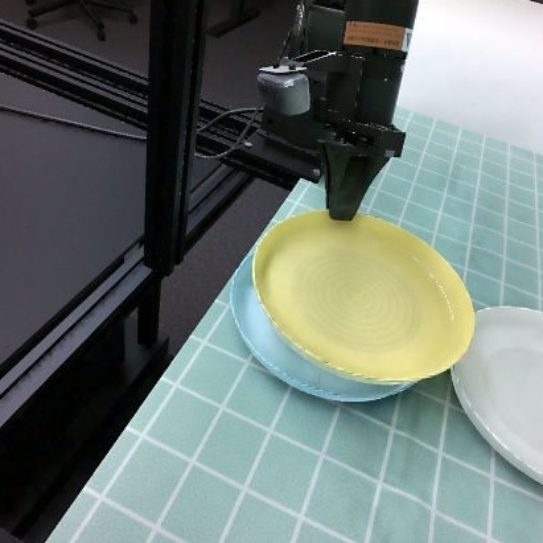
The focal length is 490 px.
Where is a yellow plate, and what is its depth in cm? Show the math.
Location: (394, 309)
Opposite edges: (257, 246), (467, 351)
Size in pixels = sqrt((467 - 257)**2 + (351 - 246)**2) = 235 px
Actual size ~ 18.5 cm
Depth = focal length * actual size / size in pixels = 490 * 18.5 / 235 = 38.6 cm
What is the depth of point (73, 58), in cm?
75.1
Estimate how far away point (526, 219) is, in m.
0.628
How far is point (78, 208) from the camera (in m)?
0.537
